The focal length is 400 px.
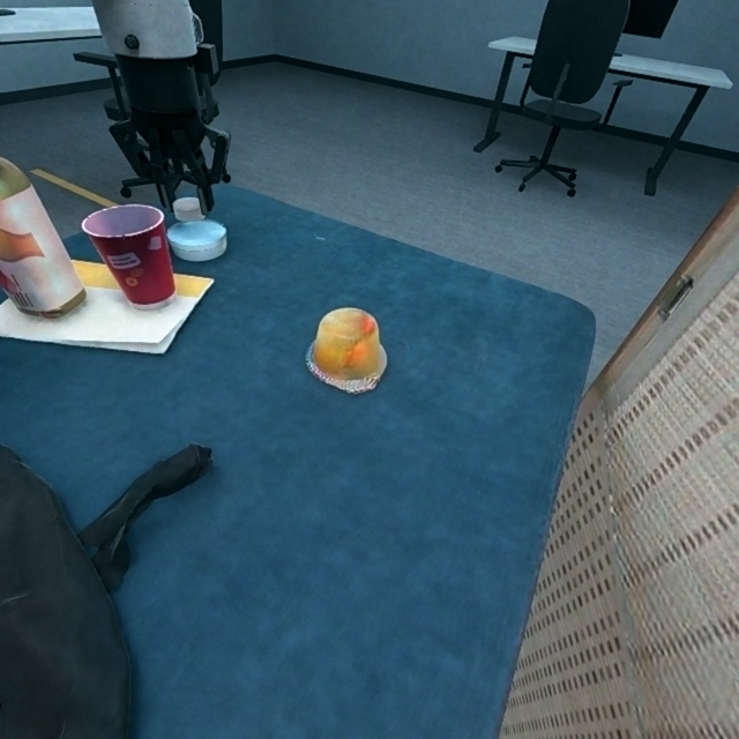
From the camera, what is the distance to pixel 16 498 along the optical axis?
29.3cm

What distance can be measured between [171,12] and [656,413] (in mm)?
626

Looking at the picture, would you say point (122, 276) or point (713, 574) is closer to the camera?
point (713, 574)

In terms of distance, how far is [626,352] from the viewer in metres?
0.470

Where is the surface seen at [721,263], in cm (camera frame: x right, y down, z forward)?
(31.5, -9.5, 36.2)

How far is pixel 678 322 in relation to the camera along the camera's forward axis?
15.84 inches

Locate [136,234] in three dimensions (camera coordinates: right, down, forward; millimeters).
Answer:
(-231, -133, 401)

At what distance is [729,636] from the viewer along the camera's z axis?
1.138ft

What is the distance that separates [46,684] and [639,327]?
1.876ft

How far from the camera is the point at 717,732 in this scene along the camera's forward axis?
0.356 m

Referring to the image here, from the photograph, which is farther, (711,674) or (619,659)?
(619,659)

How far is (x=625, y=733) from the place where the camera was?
1.501 ft

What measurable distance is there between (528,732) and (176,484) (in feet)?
2.454

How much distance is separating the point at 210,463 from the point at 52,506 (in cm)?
10.7

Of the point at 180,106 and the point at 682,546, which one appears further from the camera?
the point at 180,106

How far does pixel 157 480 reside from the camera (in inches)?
12.94

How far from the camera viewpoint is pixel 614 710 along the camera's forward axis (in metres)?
0.473

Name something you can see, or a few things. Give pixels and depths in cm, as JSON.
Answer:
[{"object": "paper cup", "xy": [151, 283], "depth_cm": 44.5}, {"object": "orange jelly cup", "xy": [353, 331], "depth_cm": 40.7}]
